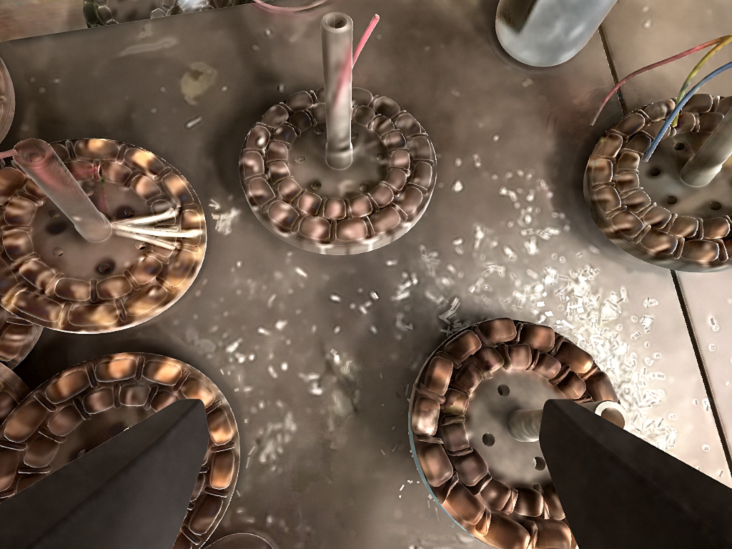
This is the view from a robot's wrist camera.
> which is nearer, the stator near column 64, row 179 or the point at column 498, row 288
The stator near column 64, row 179
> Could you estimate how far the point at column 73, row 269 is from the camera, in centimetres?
Approx. 25.9 centimetres
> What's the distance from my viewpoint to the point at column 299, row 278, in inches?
Approx. 12.0 inches
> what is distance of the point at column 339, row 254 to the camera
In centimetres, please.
Approx. 26.1 centimetres
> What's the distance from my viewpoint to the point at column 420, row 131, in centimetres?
Approx. 29.1 centimetres
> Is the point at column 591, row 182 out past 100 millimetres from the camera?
Yes
